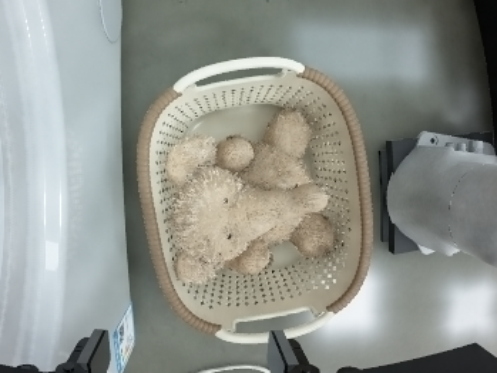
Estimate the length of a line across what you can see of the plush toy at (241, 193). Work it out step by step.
Physical span ≈ 16.4 cm
Edge pixels: (227, 136), (261, 270)
Apparent span = sqrt((261 - 227)^2 + (270 - 136)^2) = 138 px
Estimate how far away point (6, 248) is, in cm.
24.2
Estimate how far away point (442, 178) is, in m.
0.379
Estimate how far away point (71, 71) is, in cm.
32.2
